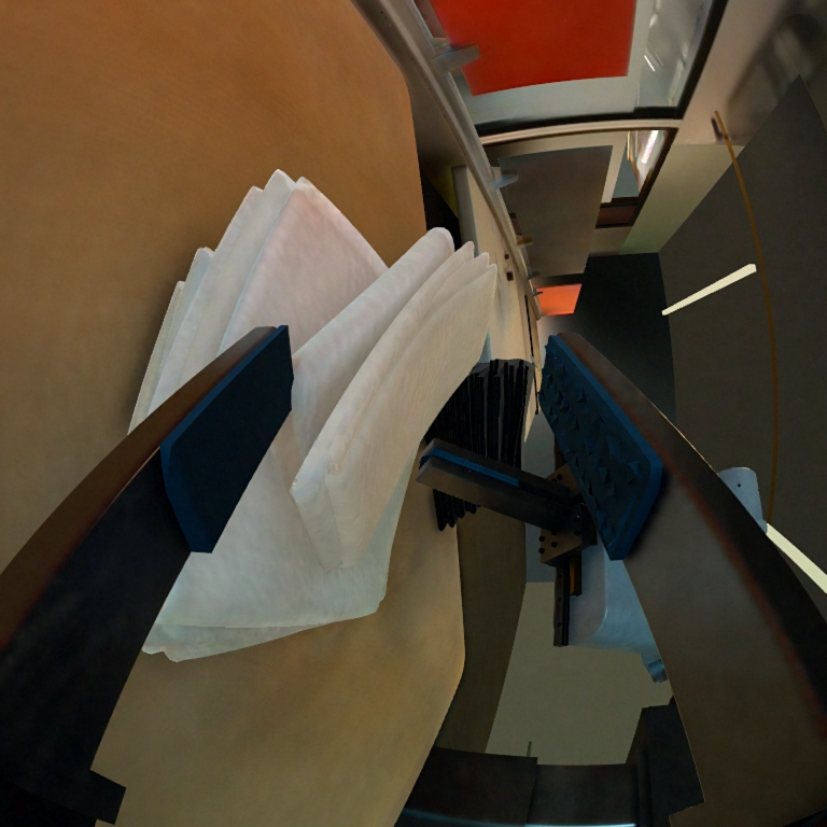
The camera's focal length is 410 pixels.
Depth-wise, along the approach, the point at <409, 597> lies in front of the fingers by 14.9 cm.
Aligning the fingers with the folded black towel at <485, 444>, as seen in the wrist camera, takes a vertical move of 18.8 cm down.
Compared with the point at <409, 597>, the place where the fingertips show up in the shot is higher.
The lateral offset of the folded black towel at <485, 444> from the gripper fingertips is 6.4 cm right.
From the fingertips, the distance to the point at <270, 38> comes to 29.2 cm.
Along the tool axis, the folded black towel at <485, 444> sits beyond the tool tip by 25.8 cm.
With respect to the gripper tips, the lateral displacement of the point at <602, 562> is 10.0 cm right.
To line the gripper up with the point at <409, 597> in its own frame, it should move 0.9 cm left and 29.7 cm down.
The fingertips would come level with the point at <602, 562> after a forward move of 4.7 cm.
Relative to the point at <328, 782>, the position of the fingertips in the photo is higher.
